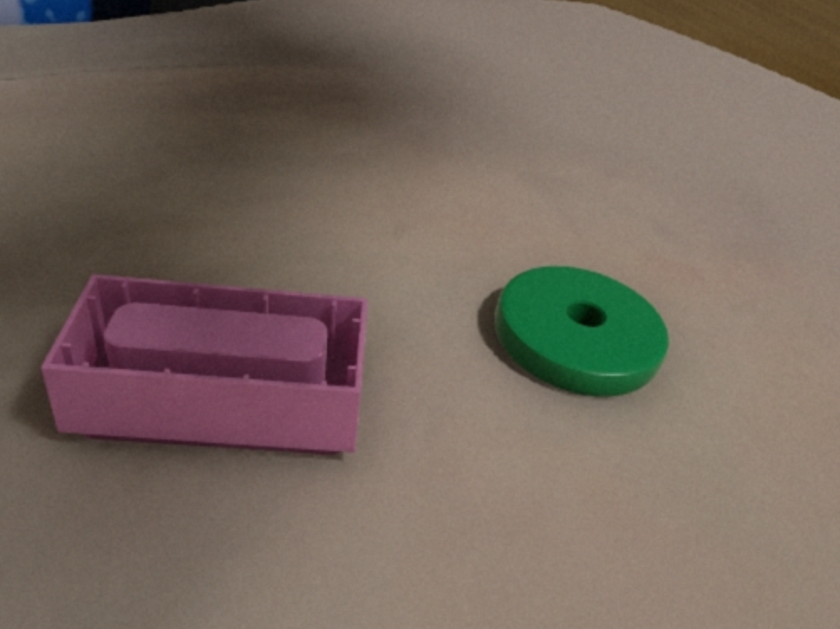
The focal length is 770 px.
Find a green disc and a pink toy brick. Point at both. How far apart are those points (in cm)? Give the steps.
Green disc: at (582, 327), depth ≈ 20.9 cm
Pink toy brick: at (186, 384), depth ≈ 15.6 cm
Gap across the image ≈ 9.1 cm
Depth gap = 20.9 - 15.6 = 5.3 cm
Total distance = √(gap across the image² + depth gap²) = √(9.1² + 5.3²) = 10.5 cm
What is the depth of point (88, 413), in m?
0.16
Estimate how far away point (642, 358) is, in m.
0.20
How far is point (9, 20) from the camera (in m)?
0.49
